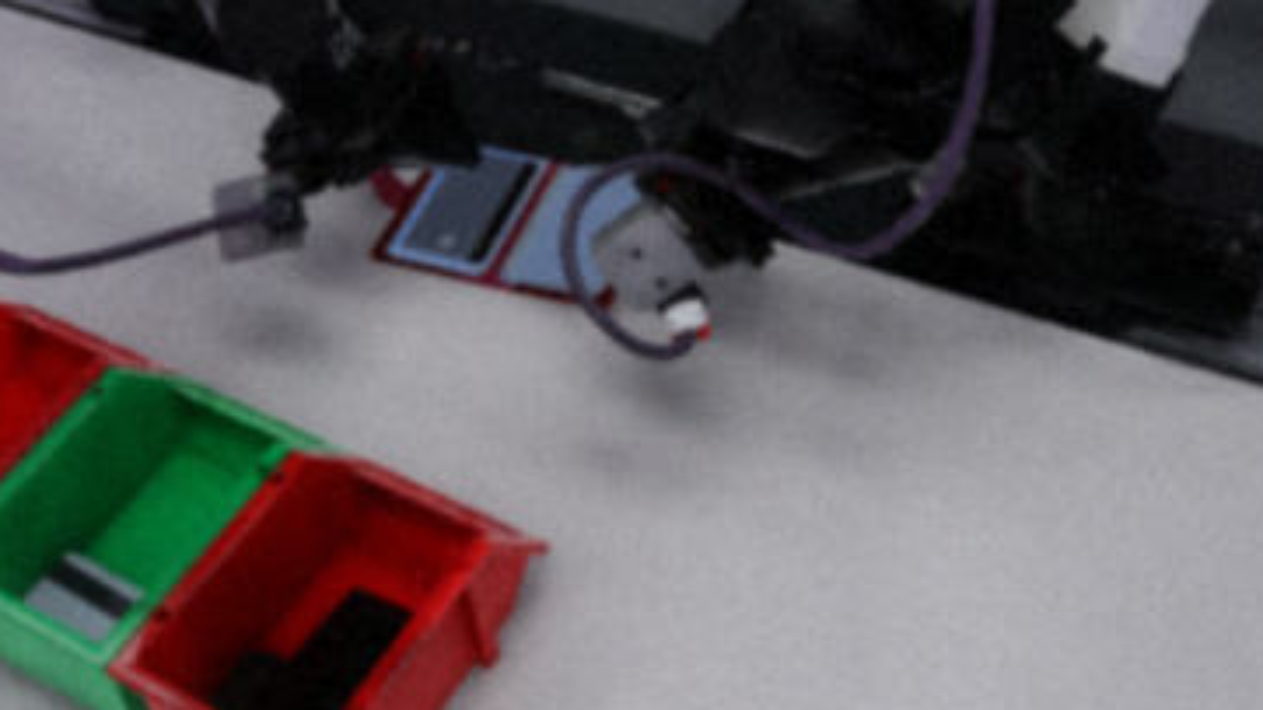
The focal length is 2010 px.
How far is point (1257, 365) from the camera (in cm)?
106.2
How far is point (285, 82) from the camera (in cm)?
106.8
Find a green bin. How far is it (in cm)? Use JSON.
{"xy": [127, 459], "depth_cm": 107.1}
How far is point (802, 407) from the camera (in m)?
1.08
